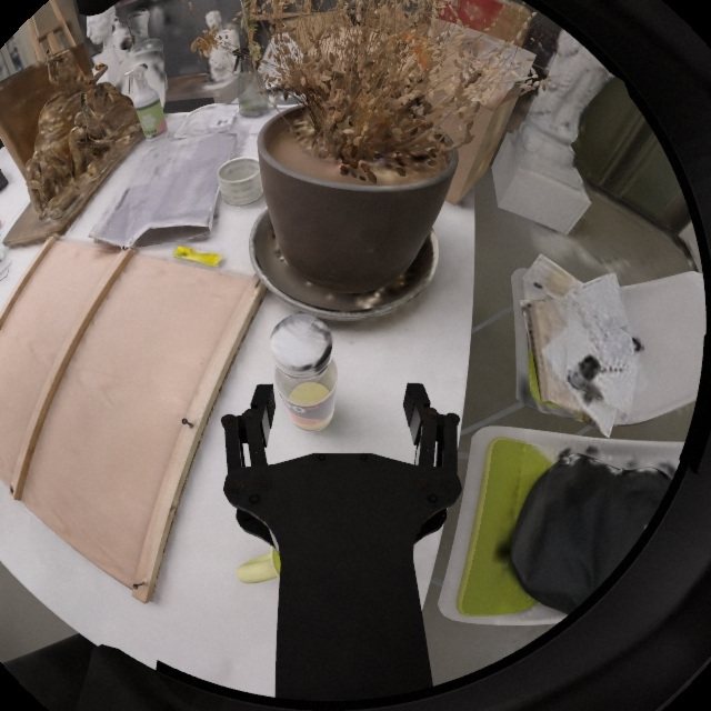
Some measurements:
> The beige board at <94, 400> to the brown sculpture at <72, 124>, how far?
(a) 43.8 centimeters
(b) 70.5 centimeters
b
> Looking at this photo, what's the depth of the pale grey paper at <166, 214>?
(a) 92.7 centimeters
(b) 194.1 centimeters
(c) 44.3 centimeters
c
> Can you estimate how far the pale grey paper at <166, 214> is from the dark plant pot at <331, 170>?
(a) 33.8 centimeters
(b) 7.8 centimeters
(c) 12.7 centimeters
(d) 20.7 centimeters
a
> Compute the norm of the vector from the spot at pixel <346, 600> to the spot at pixel <393, 199>.
(a) 50.0 centimeters
(b) 29.0 centimeters
b
> How far is the spot at pixel <519, 390> away from the spot at pixel <661, 296>?
(a) 239.3 centimeters
(b) 121.6 centimeters
(c) 61.8 centimeters
(d) 470.9 centimeters
c
> How much farther from the camera is the spot at pixel <661, 296> than the dark plant pot at <331, 170>?
(a) 28.0 centimeters
(b) 19.9 centimeters
(c) 39.6 centimeters
(d) 14.1 centimeters
c
> Estimate depth: the beige board at <94, 400>.
(a) 34.6 centimeters
(b) 54.1 centimeters
a
